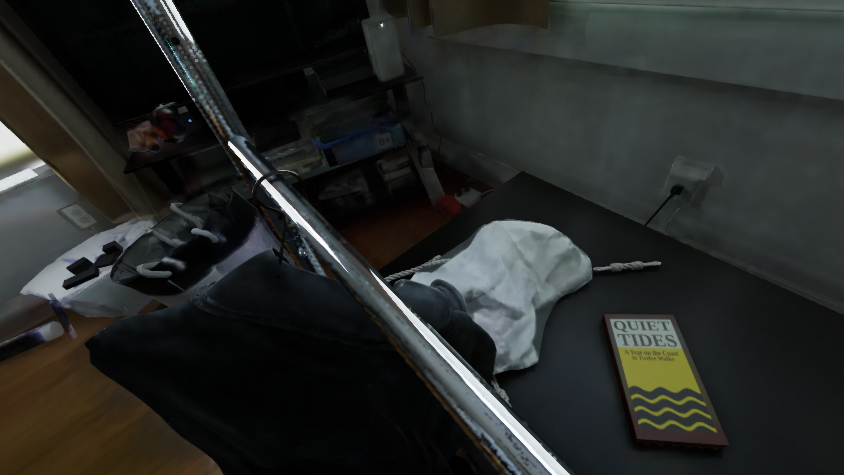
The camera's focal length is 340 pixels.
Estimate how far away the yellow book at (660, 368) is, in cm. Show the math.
Actual size: about 18.7 cm
Edge pixels: (647, 314), (681, 446)
Size in the image = sqrt((681 - 647)^2 + (446 - 314)^2) = 136 px
Distance from the camera = focal length * actual size / size in the image = 340 * 18.7 / 136 = 46.8 cm
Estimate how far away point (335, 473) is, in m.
0.674
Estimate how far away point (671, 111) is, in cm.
88.9
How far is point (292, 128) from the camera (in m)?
1.431
